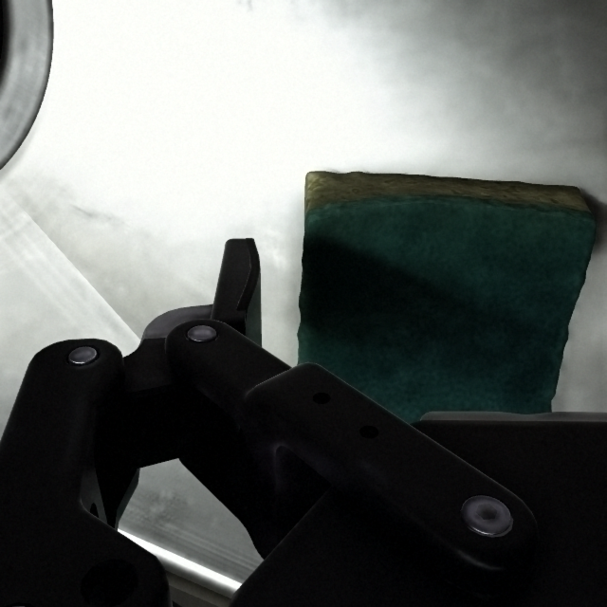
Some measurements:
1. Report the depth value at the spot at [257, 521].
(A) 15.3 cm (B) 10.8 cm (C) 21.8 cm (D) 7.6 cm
(B)
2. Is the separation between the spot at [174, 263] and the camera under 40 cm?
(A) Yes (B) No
(A)
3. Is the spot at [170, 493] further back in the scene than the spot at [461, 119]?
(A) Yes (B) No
(A)
